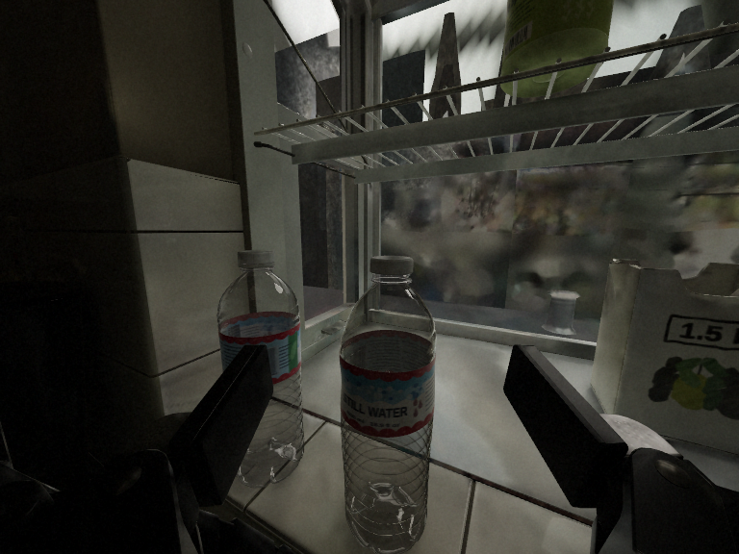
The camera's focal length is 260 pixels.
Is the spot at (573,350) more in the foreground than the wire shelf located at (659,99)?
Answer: Nope.
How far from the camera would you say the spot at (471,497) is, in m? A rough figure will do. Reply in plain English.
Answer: In camera coordinates, the spot at (471,497) has a depth of 0.22 m.
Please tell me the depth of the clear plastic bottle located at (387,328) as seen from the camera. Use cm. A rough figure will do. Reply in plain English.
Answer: The clear plastic bottle located at (387,328) lies at roughly 15 cm from the camera.
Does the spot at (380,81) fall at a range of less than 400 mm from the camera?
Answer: Nope.
